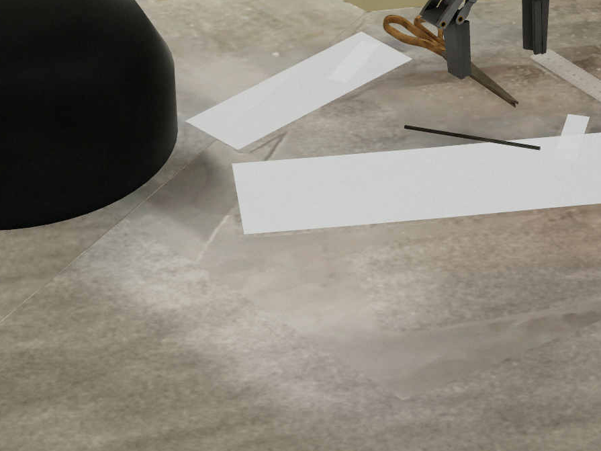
Query: If I'm looking through this camera, how far away is the spot at (6,63) (feet)?
Result: 5.8ft.
Query: Give me the depth of the scissors at (431,40). In feet, please.
Result: 6.7ft.
Query: Give an estimate of the distance between the scissors at (431,40) and the short ruler at (586,86). In feet, please.
Result: 0.6ft.
Query: Distance of the spot at (156,95) from the lens (feet)?
Result: 6.0ft.
Query: Estimate the camera's range to the thin black rod at (518,144). In feet, please.
Result: 6.1ft.
